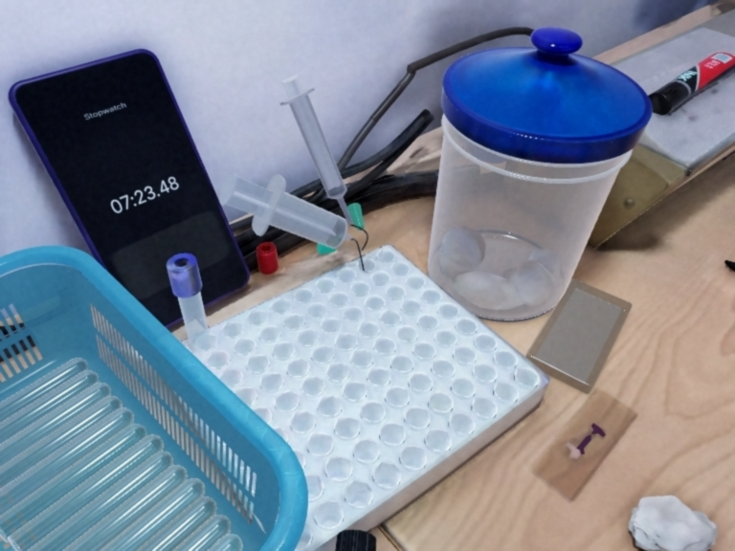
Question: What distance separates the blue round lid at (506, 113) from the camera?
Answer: 28.7 cm.

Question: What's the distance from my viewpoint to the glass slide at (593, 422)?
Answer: 32.6 cm.

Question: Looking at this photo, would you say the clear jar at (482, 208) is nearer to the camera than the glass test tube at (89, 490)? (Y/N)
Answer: N.

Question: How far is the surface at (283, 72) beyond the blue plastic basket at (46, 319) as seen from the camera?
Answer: 8.0 cm.

